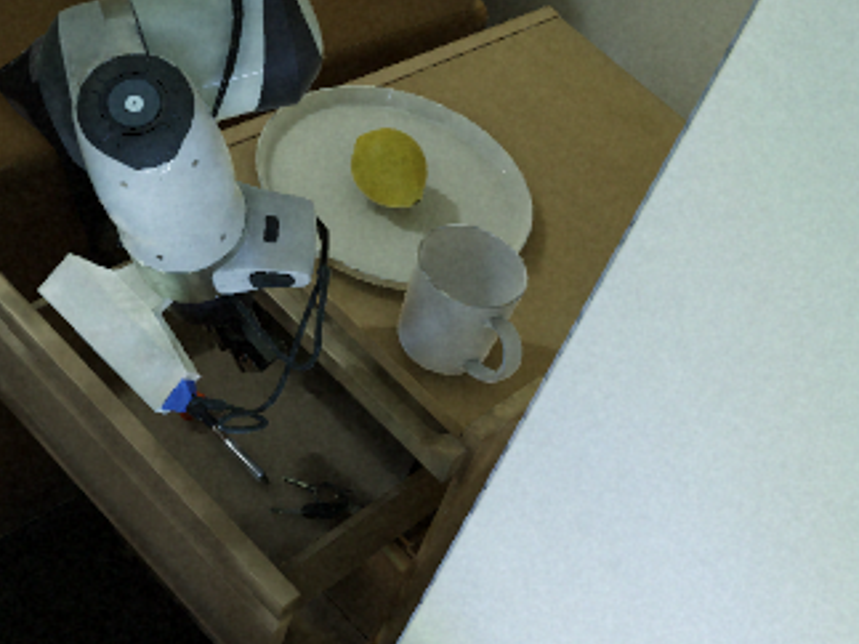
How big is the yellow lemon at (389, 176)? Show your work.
Real span ≈ 7.0 cm
Opposite edges: (389, 127), (389, 206)
Apparent span = 206 − 127 = 79 px
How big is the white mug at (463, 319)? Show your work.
Real span ≈ 12.3 cm
Opposite edges: (453, 374), (480, 228)
Apparent span = √((480 − 453)² + (374 − 228)²) = 148 px
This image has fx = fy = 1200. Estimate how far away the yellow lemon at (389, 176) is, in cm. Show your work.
Depth = focal length × real span ÷ apparent span = 1200 × 7.0 ÷ 79 = 106.3 cm
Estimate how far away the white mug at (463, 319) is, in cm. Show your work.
Depth = focal length × real span ÷ apparent span = 1200 × 12.3 ÷ 148 = 99.7 cm
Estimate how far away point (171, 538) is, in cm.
98.3
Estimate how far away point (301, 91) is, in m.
0.817
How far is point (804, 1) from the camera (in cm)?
39.4
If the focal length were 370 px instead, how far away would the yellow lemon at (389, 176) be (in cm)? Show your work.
Depth = focal length × real span ÷ apparent span = 370 × 7.0 ÷ 79 = 32.8 cm
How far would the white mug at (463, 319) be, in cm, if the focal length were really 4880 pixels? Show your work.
Depth = focal length × real span ÷ apparent span = 4880 × 12.3 ÷ 148 = 405.6 cm
